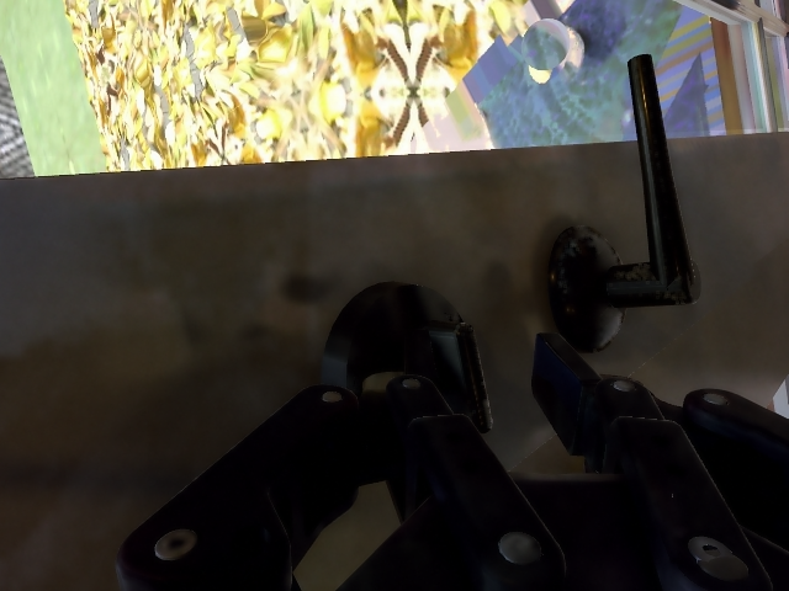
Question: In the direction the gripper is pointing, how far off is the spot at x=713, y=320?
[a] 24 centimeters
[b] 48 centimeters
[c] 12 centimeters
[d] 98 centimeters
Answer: a

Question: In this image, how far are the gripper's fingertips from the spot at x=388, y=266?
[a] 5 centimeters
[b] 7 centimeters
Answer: a

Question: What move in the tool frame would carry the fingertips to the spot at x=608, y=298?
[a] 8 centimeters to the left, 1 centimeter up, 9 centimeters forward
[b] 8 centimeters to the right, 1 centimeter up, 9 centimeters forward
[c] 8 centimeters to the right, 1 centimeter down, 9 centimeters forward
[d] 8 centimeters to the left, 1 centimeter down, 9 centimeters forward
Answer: c

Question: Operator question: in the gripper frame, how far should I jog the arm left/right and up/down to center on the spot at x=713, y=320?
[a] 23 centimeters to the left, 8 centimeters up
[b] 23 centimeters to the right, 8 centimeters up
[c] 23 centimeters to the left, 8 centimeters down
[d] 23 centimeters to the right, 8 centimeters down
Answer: d

